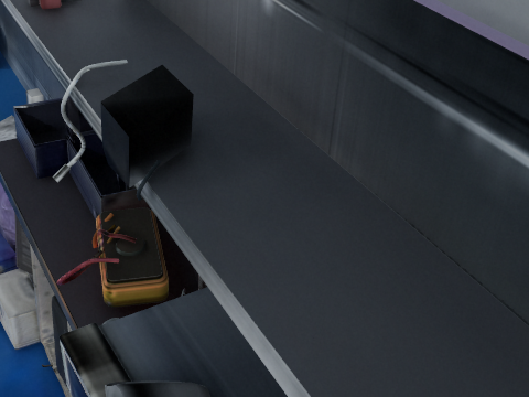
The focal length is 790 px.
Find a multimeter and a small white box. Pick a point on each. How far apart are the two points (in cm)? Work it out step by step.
Multimeter: at (138, 247), depth ~ 109.3 cm
Small white box: at (17, 289), depth ~ 165.6 cm
Offset in the image plane ~ 31.1 cm
Depth offset = 165.6 - 109.3 = 56.3 cm
Straight-line distance = sqrt(offset in the image plane**2 + depth offset**2) = sqrt(31.1**2 + 56.3**2) = 64.3 cm
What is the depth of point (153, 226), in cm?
114.2
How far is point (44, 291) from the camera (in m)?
1.564
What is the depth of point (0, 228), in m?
1.836
